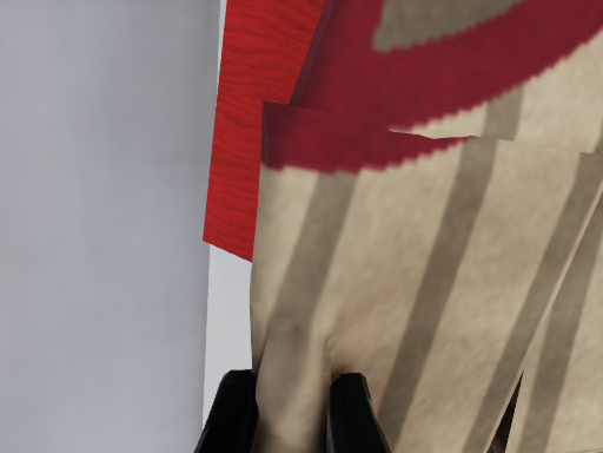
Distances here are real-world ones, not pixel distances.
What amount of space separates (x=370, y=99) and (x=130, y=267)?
1.141ft

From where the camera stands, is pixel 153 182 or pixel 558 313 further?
pixel 153 182

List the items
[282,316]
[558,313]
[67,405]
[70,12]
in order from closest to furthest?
[282,316]
[558,313]
[70,12]
[67,405]

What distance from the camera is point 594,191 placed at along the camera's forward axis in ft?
0.472

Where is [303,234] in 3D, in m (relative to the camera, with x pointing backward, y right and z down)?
(-0.125, 0.000, 0.001)

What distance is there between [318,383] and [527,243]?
0.184 feet

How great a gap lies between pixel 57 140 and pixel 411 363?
0.284 metres

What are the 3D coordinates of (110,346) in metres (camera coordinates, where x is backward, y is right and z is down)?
(-0.452, -0.123, 0.077)

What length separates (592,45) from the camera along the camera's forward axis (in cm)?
13.6

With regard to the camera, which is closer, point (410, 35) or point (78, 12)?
point (410, 35)

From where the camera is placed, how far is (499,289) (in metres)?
0.148

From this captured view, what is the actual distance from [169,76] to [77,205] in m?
0.099

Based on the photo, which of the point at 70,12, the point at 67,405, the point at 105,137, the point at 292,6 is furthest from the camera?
the point at 67,405

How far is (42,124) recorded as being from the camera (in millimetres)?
362

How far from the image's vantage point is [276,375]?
0.382 ft

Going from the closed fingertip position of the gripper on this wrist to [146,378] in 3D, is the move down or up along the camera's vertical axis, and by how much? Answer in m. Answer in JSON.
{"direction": "down", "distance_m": 0.074}

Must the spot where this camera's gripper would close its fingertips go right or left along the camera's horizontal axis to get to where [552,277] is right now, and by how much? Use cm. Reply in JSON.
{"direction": "right", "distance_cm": 5.6}

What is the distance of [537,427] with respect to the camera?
0.170m

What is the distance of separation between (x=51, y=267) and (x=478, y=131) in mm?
315

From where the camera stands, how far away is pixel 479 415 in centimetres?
16.4

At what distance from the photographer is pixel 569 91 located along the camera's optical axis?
0.137m

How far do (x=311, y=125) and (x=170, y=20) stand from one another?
12.76 inches

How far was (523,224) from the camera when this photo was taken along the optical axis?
14.2cm

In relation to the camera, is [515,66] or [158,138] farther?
[158,138]

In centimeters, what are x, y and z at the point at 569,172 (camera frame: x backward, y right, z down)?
(-14.0, 5.3, -1.1)

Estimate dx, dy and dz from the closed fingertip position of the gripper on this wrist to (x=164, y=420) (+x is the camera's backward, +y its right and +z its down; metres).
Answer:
(-0.395, -0.102, 0.112)

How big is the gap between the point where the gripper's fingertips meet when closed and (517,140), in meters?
0.066
